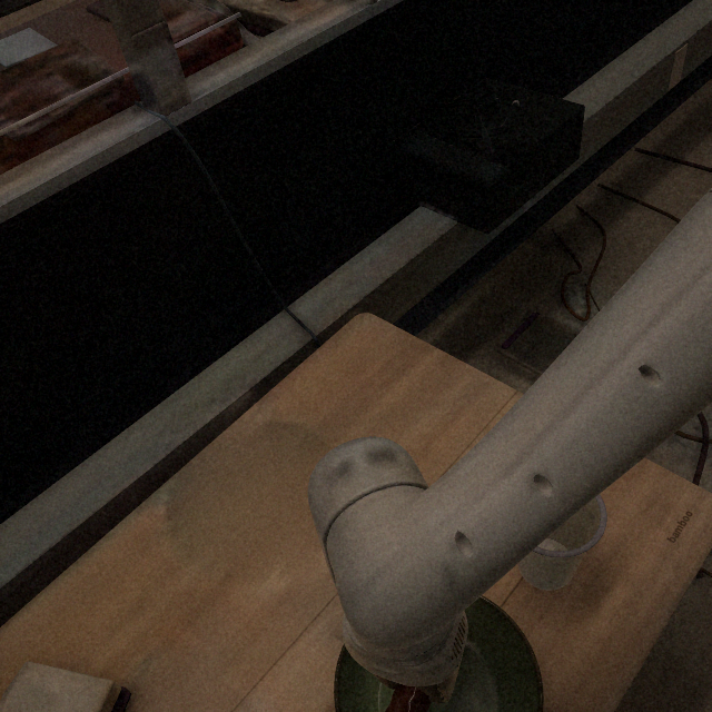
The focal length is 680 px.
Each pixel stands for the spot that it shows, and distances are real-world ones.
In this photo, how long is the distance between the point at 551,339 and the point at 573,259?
31.4 cm

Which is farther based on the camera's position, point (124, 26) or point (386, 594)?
point (124, 26)

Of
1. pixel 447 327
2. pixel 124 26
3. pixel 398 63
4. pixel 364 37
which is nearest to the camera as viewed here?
pixel 124 26

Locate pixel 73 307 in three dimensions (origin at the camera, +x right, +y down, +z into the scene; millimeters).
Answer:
(-401, -69, 964)

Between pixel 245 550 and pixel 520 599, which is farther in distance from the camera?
pixel 245 550

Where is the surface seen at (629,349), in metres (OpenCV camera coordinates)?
(0.146, -0.003, 0.361)

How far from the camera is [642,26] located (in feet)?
5.870

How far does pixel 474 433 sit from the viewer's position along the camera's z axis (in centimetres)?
92.5

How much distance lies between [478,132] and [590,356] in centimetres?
96.1

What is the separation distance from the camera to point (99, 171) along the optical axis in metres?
0.898

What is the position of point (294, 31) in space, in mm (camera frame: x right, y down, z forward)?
(-94, -492, 1029)

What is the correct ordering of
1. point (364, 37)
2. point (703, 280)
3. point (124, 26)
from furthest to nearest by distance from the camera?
1. point (364, 37)
2. point (124, 26)
3. point (703, 280)

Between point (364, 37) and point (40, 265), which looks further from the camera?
point (364, 37)

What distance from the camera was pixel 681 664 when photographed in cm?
110.6

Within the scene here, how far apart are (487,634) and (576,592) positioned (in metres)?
0.120

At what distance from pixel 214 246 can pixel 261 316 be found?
0.645 feet

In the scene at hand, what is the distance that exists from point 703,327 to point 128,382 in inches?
36.62

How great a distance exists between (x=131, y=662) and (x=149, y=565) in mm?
118

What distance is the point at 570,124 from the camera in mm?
1264

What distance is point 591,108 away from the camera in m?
1.485

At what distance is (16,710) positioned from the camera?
711 mm

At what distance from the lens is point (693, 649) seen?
111.9 centimetres

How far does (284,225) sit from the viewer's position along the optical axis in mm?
1186
